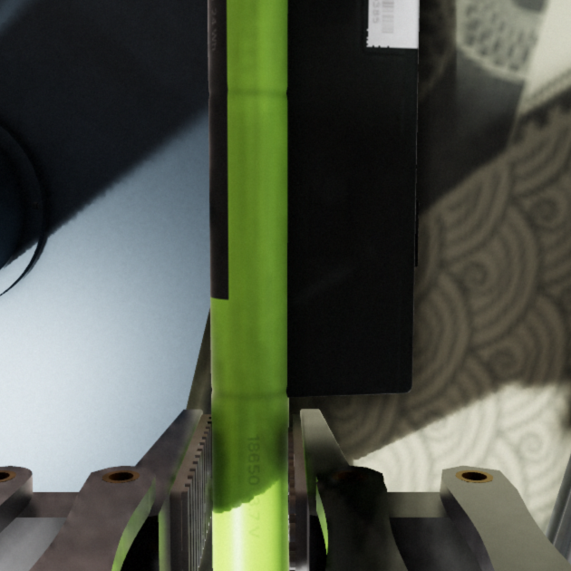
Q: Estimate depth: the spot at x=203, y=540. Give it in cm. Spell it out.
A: Sixteen centimetres
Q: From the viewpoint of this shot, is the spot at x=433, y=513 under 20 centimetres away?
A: Yes
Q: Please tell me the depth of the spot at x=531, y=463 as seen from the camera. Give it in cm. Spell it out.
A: Twenty centimetres
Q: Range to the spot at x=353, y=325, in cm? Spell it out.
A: Eighteen centimetres
